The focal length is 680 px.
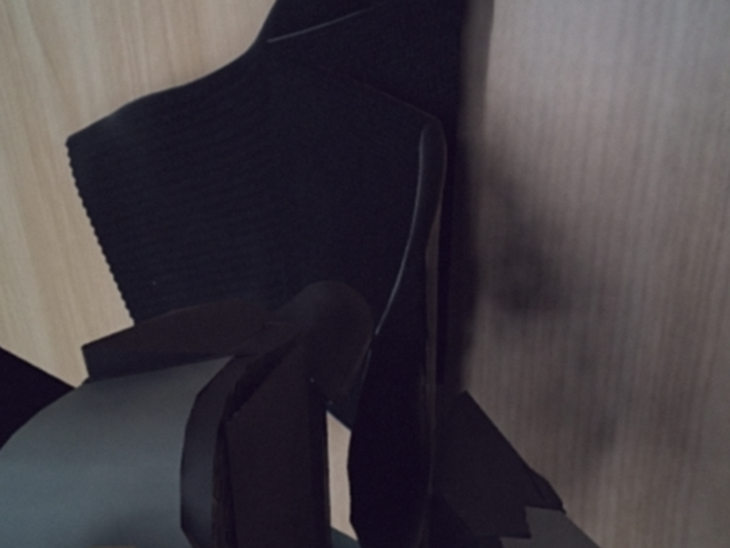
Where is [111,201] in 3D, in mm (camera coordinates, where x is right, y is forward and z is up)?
(-74, 203, 21)

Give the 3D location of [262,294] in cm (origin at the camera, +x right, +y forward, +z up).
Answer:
(-2.7, 18.0, -0.5)

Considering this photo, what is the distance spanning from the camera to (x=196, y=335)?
0.219 ft

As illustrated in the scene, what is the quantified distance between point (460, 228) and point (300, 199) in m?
0.037

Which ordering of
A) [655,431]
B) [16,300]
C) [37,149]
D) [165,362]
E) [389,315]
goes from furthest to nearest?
[16,300]
[37,149]
[655,431]
[389,315]
[165,362]

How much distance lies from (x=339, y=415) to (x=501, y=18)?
0.319ft

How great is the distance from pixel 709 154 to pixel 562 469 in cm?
7.2

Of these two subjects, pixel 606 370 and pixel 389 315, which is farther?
pixel 606 370

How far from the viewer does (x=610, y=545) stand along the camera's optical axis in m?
0.140

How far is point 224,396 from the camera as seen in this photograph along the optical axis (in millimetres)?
61

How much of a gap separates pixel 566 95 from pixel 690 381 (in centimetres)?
5.6

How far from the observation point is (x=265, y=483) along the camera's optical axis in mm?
68

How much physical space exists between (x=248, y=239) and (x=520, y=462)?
11.0cm

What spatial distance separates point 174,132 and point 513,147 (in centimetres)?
9.1

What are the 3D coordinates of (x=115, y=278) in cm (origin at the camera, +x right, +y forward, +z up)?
(-7.7, 21.4, -0.1)

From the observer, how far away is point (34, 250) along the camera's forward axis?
0.275m

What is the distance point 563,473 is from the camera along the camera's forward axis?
5.62 inches

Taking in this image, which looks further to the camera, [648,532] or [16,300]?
[16,300]

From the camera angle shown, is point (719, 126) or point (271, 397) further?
point (719, 126)

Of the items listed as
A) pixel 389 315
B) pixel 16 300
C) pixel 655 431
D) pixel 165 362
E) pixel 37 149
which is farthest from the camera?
pixel 16 300

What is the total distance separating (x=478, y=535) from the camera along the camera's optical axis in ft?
0.237

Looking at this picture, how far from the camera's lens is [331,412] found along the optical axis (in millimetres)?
169

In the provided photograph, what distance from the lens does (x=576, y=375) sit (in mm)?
134
